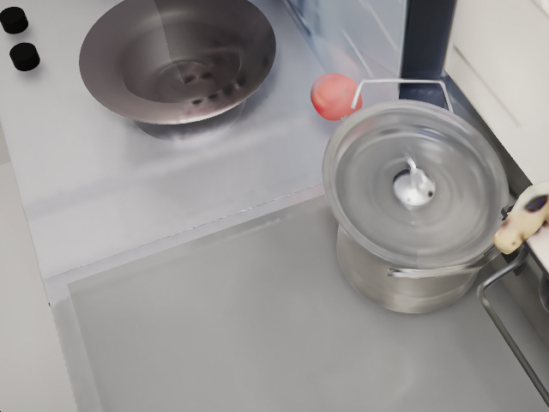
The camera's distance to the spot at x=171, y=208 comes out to 972 mm.
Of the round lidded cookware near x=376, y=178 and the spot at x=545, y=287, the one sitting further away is the round lidded cookware near x=376, y=178.
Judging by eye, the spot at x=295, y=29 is 1153 mm from the camera.
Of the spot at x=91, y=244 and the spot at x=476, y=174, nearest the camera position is the spot at x=476, y=174.
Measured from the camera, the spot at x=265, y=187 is 982 mm away.
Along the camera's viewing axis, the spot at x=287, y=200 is 971 mm out.
